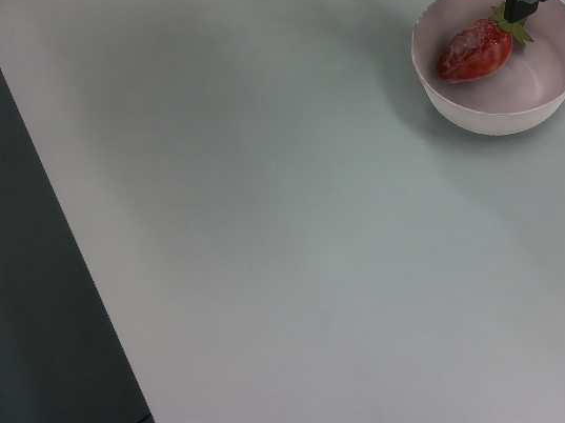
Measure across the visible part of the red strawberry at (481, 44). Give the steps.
True size ≈ 4.0 cm
Edges: (466, 25), (499, 68)
Size in pixels = √((499 - 466)² + (68 - 25)²) = 54 px
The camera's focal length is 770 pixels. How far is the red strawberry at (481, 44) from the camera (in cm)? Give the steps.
Distance = focal length · true size / size in pixels = 770 · 4.0 / 54 = 57.0 cm
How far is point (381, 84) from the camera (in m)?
0.573
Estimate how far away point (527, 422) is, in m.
0.438
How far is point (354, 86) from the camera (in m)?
0.575
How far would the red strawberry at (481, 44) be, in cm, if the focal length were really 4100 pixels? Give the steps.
Distance = focal length · true size / size in pixels = 4100 · 4.0 / 54 = 303.7 cm
